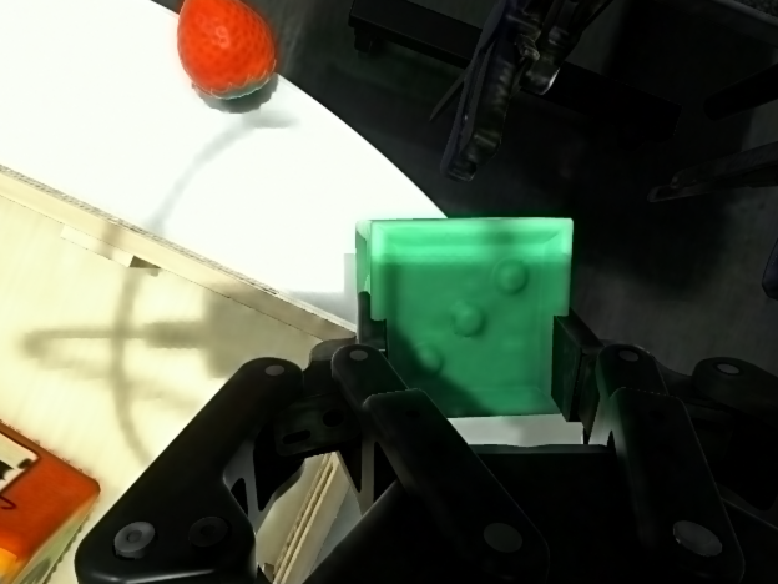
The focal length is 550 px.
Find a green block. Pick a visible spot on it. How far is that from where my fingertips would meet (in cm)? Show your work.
Where the fingertips would meet: pixel (453, 318), depth ≈ 17.0 cm
Green block: pixel (446, 310), depth ≈ 14.7 cm
Ahead = object depth - fingertip depth = 14.7 - 17.0 = -2.3 cm
Right of the fingertips ≈ -0.6 cm
Down from the fingertips ≈ -0.3 cm
Distance = sqrt(ahead^2 + right^2 + down^2) = sqrt((-2.3)^2 + (-0.6)^2 + (-0.3)^2) = 2.4 cm
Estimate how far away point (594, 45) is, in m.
1.028
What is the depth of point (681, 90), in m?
1.042
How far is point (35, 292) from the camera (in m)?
0.273
